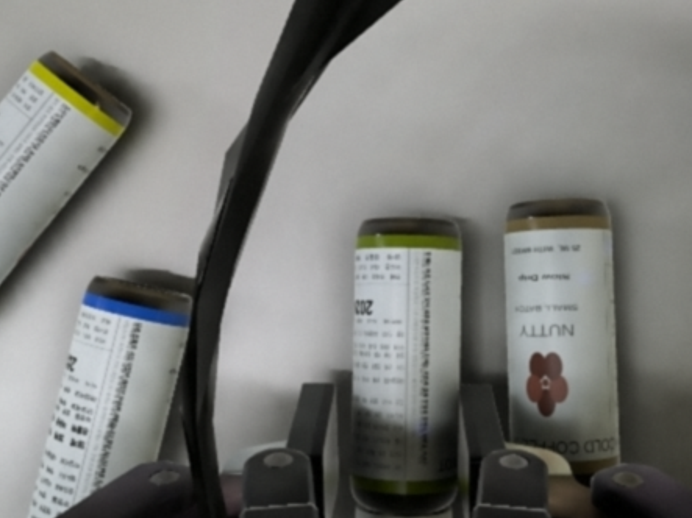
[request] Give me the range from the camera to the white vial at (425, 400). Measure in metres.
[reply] Approximately 0.194 metres
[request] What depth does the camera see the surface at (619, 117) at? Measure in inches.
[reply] Approximately 8.6 inches
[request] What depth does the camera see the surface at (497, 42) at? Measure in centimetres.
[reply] Approximately 22.1 centimetres
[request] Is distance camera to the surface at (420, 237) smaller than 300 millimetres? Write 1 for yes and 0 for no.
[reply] 1
